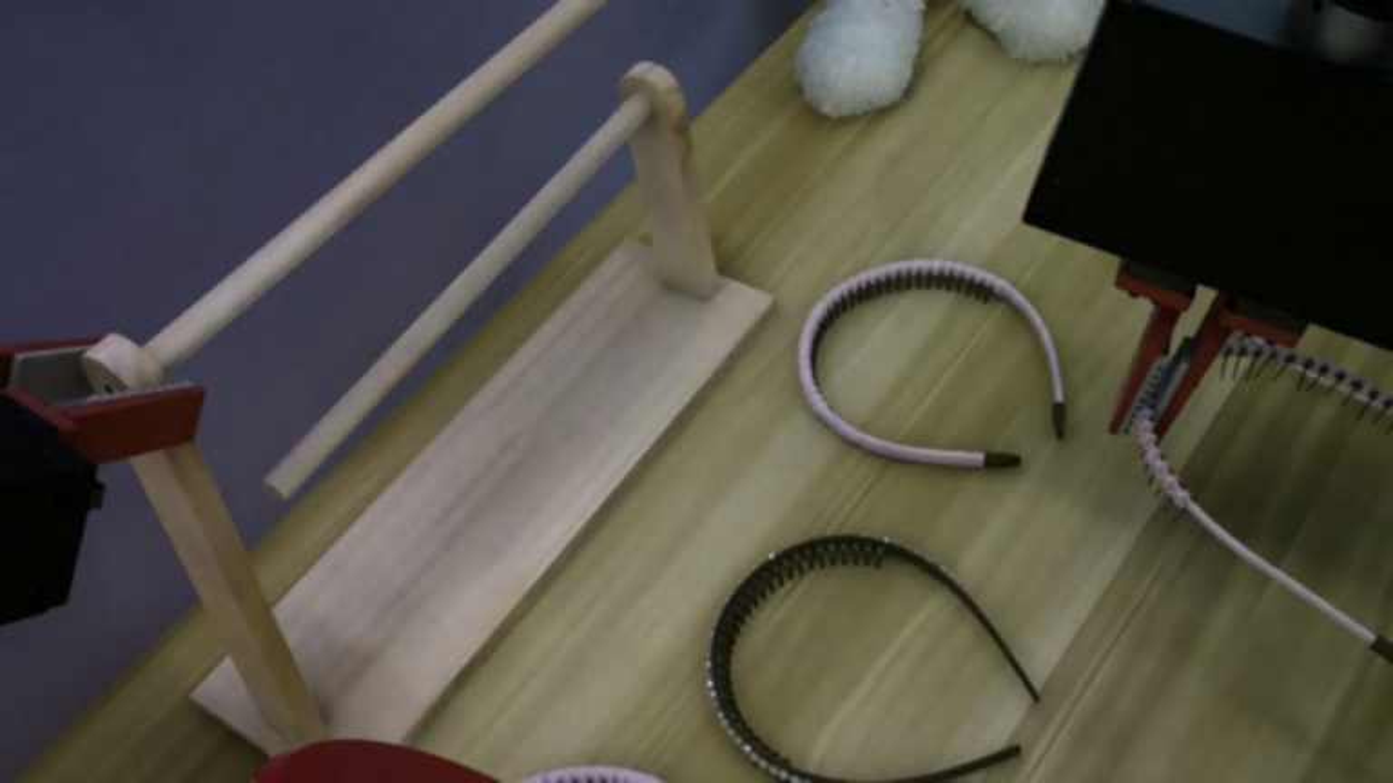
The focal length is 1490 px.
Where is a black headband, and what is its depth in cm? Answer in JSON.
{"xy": [860, 542], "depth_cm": 68.3}
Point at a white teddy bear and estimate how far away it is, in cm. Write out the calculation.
Position in the image: (875, 62)
Edge pixels: (794, 58), (915, 58)
Apparent size = 915 − 794 = 121 px
Real size ≈ 7.3 cm
Depth = focal length × real size ÷ apparent size = 1490 × 7.3 ÷ 121 = 89.9 cm
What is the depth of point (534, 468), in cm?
73.9
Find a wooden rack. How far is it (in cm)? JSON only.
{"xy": [329, 658], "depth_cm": 68.1}
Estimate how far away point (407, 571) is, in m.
0.708
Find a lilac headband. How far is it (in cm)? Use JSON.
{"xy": [911, 267], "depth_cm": 78.7}
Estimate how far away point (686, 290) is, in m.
0.801
